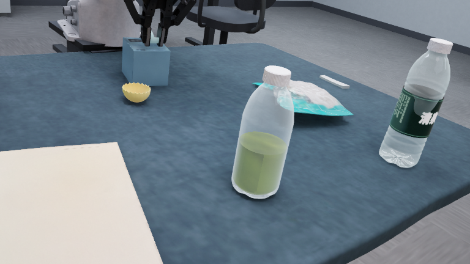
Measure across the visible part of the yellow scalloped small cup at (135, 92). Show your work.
True size ≈ 4.4 cm
Edges: (123, 92), (149, 92)
Size in the image = 149 - 123 = 26 px
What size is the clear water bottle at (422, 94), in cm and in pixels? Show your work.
True size ≈ 17.2 cm
Edges: (396, 164), (438, 53)
Size in the image = √((438 - 396)² + (164 - 53)²) = 119 px
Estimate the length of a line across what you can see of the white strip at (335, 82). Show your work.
True size ≈ 8.0 cm
Edges: (319, 75), (349, 88)
Size in the image = √((349 - 319)² + (88 - 75)²) = 33 px
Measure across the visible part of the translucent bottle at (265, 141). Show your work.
True size ≈ 5.9 cm
Edges: (238, 136), (288, 146)
Size in the image = √((288 - 238)² + (146 - 136)²) = 51 px
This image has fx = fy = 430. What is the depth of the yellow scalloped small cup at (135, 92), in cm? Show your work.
Distance from the camera = focal length × true size / size in the image = 430 × 4.4 / 26 = 72.8 cm
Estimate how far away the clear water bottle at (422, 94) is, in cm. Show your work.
Distance from the camera = focal length × true size / size in the image = 430 × 17.2 / 119 = 62.2 cm
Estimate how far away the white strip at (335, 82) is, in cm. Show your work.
Distance from the camera = focal length × true size / size in the image = 430 × 8.0 / 33 = 104.2 cm
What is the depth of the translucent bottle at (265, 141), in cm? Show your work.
Distance from the camera = focal length × true size / size in the image = 430 × 5.9 / 51 = 49.7 cm
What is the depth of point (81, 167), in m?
0.501
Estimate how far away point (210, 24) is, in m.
2.706
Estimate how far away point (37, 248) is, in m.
0.380
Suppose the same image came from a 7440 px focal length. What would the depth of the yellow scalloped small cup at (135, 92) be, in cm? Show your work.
Distance from the camera = focal length × true size / size in the image = 7440 × 4.4 / 26 = 1259.1 cm
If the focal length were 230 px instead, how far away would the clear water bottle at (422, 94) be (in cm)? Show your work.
Distance from the camera = focal length × true size / size in the image = 230 × 17.2 / 119 = 33.2 cm
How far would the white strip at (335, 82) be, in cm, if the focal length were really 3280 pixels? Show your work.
Distance from the camera = focal length × true size / size in the image = 3280 × 8.0 / 33 = 795.2 cm
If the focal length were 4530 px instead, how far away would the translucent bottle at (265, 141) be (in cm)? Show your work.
Distance from the camera = focal length × true size / size in the image = 4530 × 5.9 / 51 = 524.1 cm
